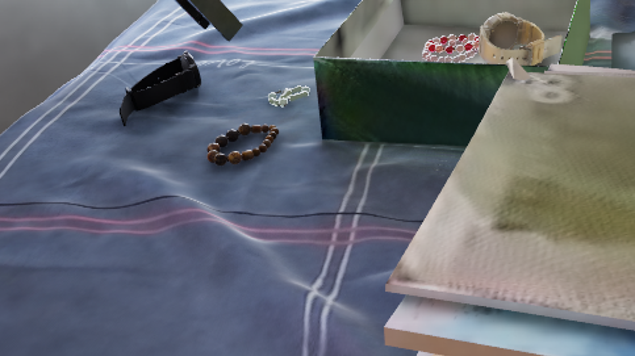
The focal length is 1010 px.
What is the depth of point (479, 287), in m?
0.456
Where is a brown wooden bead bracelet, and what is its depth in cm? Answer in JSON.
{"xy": [234, 155], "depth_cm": 82.9}
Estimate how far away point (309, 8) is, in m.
1.141
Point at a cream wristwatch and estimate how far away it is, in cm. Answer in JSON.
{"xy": [504, 26], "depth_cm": 97.8}
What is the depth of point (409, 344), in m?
0.449
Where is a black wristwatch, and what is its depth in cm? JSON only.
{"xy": [146, 88], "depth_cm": 93.4}
